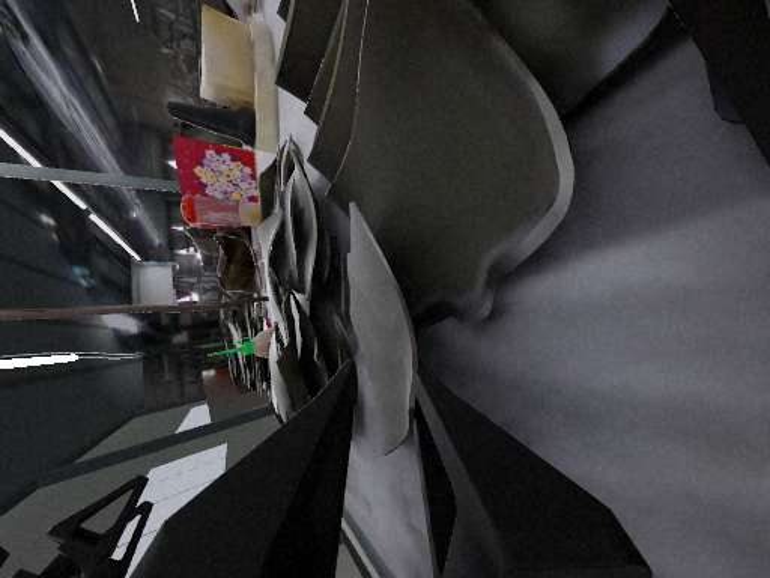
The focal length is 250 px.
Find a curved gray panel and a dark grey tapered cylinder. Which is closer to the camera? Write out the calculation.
Curved gray panel: at (390, 342), depth ≈ 13.5 cm
Dark grey tapered cylinder: at (238, 122), depth ≈ 45.7 cm
Depths: 13.5 < 45.7
Answer: curved gray panel
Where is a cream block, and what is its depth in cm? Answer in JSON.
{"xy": [239, 54], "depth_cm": 43.2}
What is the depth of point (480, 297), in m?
0.108
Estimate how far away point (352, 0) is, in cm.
11.4
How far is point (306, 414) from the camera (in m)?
0.067
